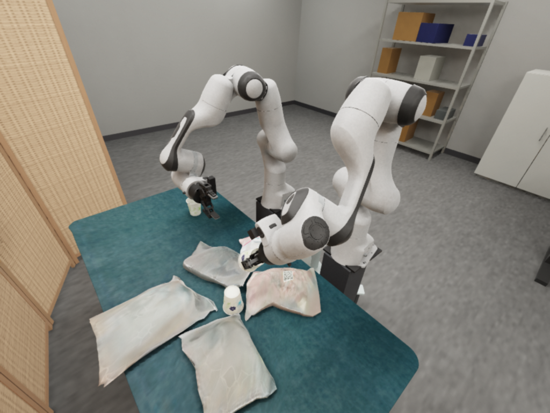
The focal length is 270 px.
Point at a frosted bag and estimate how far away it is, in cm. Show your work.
Position in the image: (272, 284)
Edges: (246, 295), (318, 290)
Size in the image = √((318 − 246)² + (295 − 290)²) = 72 px
True size ≈ 26.7 cm
Distance from the camera = focal length × true size / size in the image = 270 × 26.7 / 72 = 100.1 cm
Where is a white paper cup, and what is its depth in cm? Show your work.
Position in the image: (233, 294)
Edges: (233, 285), (233, 313)
Size in the image = 313 − 285 = 28 px
True size ≈ 9.6 cm
Distance from the camera = focal length × true size / size in the image = 270 × 9.6 / 28 = 92.6 cm
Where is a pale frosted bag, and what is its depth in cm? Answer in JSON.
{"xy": [180, 307], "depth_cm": 88.5}
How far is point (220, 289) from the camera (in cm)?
100.2
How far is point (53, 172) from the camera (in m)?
1.655
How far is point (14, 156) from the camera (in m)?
1.468
